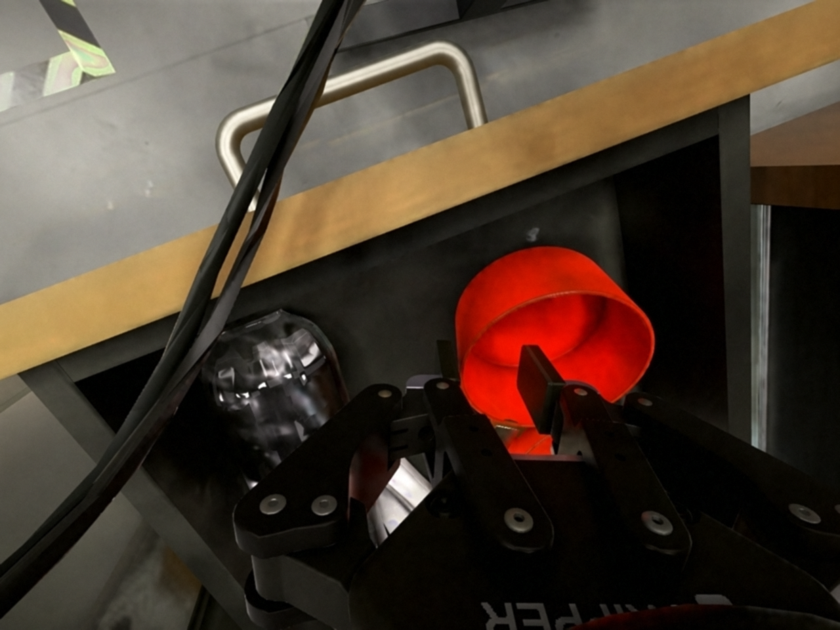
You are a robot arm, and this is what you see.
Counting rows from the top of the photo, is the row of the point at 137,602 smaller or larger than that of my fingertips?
larger
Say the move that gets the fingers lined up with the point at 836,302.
right 7.5 in, up 0.6 in
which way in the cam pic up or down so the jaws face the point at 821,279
up
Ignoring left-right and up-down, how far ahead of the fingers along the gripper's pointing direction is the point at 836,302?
1.4 in
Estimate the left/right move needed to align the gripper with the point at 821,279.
right 7.3 in
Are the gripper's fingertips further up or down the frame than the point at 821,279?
down
